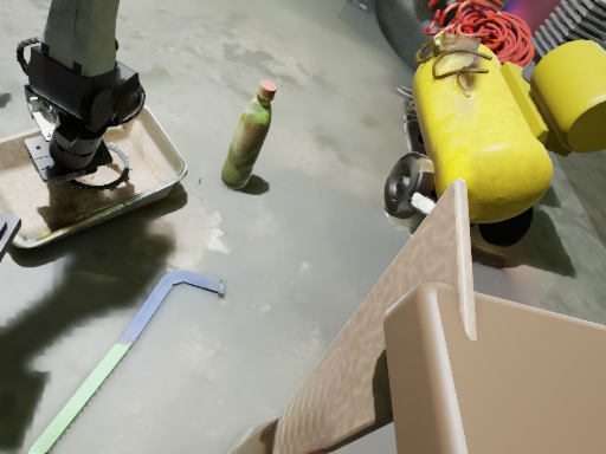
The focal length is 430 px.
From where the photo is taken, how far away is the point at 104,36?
0.462 m

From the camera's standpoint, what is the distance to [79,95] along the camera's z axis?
474 mm

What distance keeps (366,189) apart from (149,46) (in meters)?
0.645

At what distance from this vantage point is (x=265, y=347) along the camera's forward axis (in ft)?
2.315

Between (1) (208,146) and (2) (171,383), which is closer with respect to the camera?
(2) (171,383)

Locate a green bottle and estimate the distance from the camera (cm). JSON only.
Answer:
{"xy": [255, 128], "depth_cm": 76.5}

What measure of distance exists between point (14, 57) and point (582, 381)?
3.515ft

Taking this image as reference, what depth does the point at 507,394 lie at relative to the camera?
0.252 meters

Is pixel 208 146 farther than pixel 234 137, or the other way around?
pixel 208 146

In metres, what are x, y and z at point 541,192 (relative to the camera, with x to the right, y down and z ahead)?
(0.489, -0.072, 0.882)

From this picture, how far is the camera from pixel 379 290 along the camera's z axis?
38.6 centimetres

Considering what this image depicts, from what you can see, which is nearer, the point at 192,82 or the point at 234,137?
the point at 234,137

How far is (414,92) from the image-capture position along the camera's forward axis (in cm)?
112.9

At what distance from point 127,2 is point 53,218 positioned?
0.739m

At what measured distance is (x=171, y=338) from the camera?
25.77 inches

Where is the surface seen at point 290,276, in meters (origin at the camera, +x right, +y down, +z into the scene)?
(-0.023, 0.093, 0.811)

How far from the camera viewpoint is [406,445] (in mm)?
251

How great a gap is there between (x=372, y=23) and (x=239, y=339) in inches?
51.33
